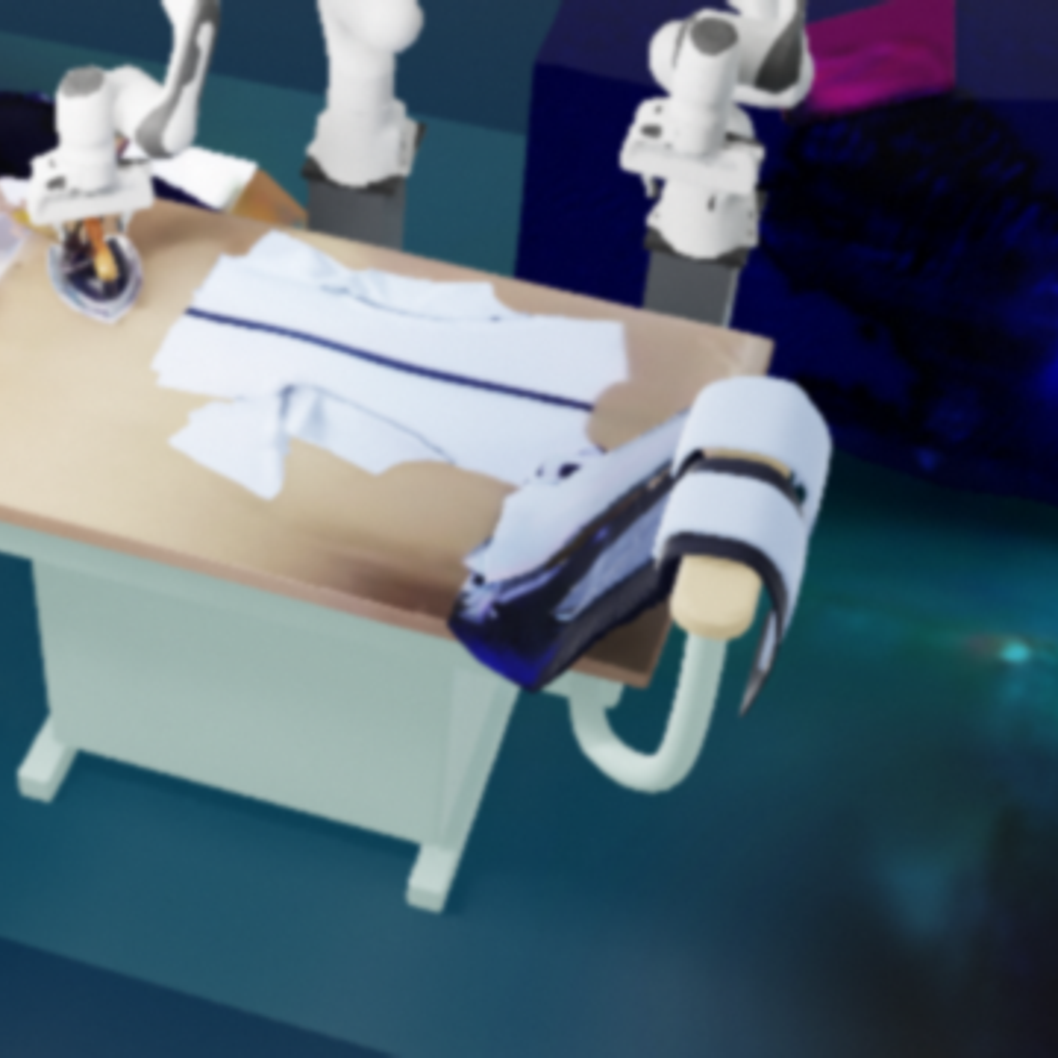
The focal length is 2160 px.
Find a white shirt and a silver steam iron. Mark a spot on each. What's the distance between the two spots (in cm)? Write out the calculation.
White shirt: pixel (462, 377), depth: about 340.6 cm
Silver steam iron: pixel (95, 274), depth: about 349.8 cm
Offset across the image: about 61.3 cm
Depth offset = 349.8 - 340.6 = 9.2 cm
Distance = sqrt(offset across the image^2 + depth offset^2) = sqrt(61.3^2 + 9.2^2) = 62.0 cm
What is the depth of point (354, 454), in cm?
328.0
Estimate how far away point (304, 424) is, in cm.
331.8
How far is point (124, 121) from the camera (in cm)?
334.1
